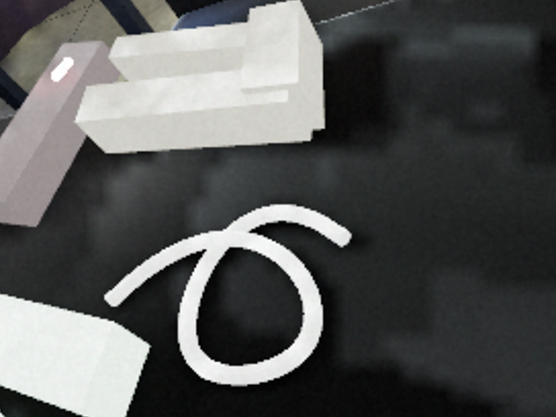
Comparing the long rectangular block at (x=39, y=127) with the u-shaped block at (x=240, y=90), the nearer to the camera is the u-shaped block.
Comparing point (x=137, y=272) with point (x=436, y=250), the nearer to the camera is point (x=436, y=250).
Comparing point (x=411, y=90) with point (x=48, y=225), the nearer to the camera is point (x=411, y=90).
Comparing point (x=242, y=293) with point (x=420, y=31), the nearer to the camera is point (x=242, y=293).
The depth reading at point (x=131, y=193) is 41.3 cm.
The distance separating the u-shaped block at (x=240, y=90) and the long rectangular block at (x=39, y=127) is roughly 18.7 cm.
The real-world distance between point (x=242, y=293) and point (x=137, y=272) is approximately 7.2 cm.
